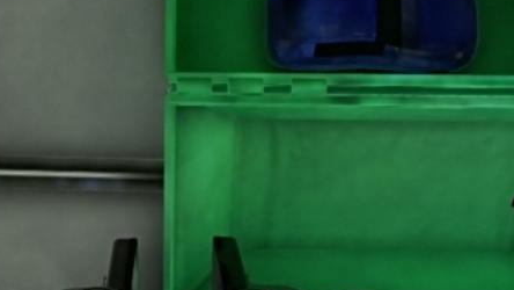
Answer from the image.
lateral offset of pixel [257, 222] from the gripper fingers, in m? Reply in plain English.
Lining my fingers up with pixel [257, 222] takes a sideways move of 0.026 metres right.

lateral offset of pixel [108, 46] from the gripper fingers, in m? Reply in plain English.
Lining my fingers up with pixel [108, 46] takes a sideways move of 0.023 metres left.

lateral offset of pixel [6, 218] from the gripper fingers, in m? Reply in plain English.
Lining my fingers up with pixel [6, 218] takes a sideways move of 0.054 metres left.

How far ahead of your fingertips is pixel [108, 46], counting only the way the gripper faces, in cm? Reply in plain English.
Ignoring sideways offset, pixel [108, 46] is ahead of the fingertips along the gripper's axis by 7.3 centimetres.

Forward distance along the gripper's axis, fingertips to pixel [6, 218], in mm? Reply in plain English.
The forward offset of pixel [6, 218] from the gripper's fingertips along the tool axis is 43 millimetres.

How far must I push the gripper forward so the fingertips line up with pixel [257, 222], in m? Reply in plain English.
The remaining forward travel before the fingers are even with pixel [257, 222] is 0.032 metres.

